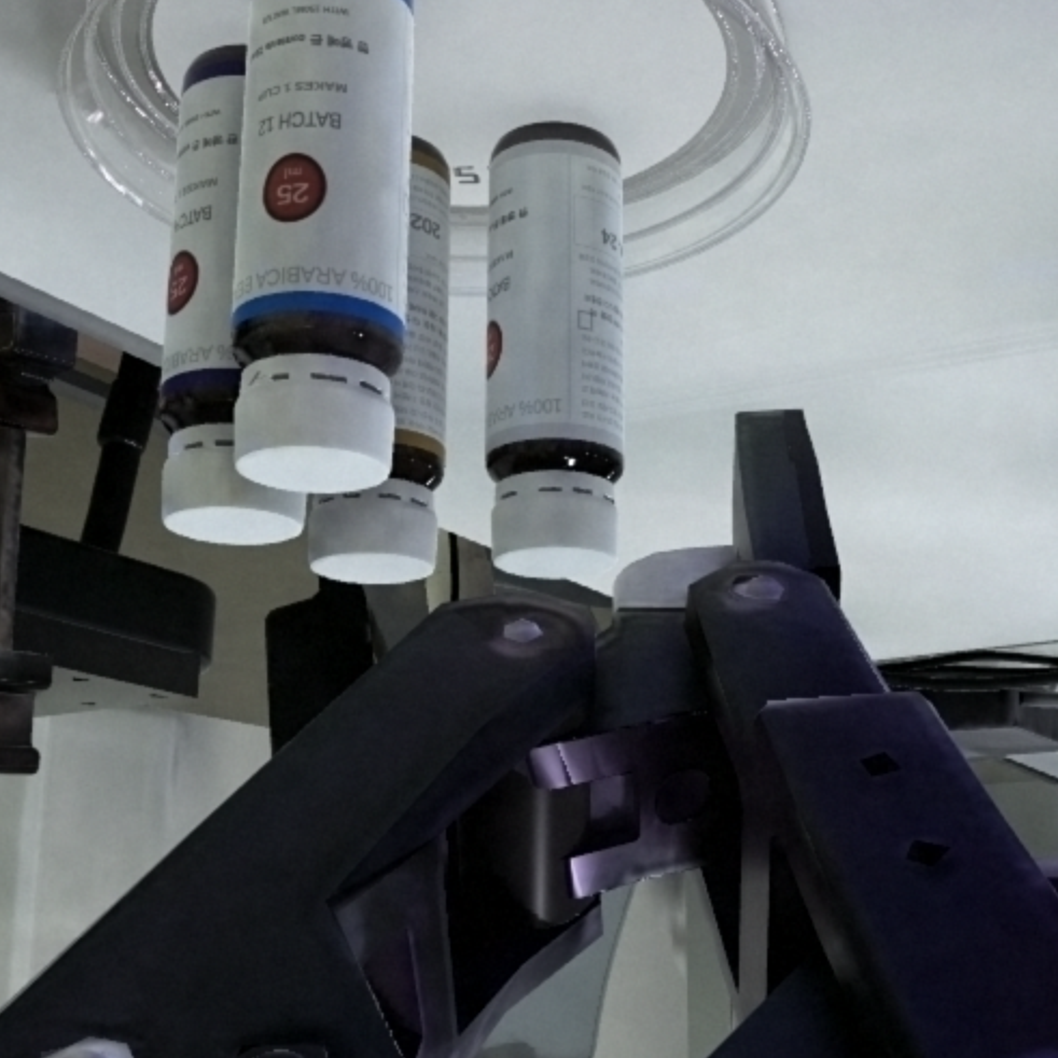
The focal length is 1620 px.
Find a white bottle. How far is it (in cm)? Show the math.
Position in the image: (328, 173)
Endpoints: (241, 151), (409, 160)
Apparent span = √((409 − 241)² + (160 − 151)²) = 168 px
Actual span ≈ 2.4 cm
Distance = focal length × actual span / apparent span = 1620 × 2.4 / 168 = 23.1 cm
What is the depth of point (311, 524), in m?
0.274
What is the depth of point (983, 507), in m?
0.531
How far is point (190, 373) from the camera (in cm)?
24.6
